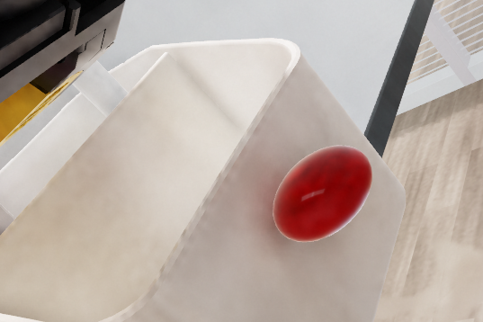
What's the actual width across the red ovoid located at (327, 209)?
Answer:
1.2 inches
Depth estimate for the red ovoid located at (327, 209), please.
Answer:
6.1 inches
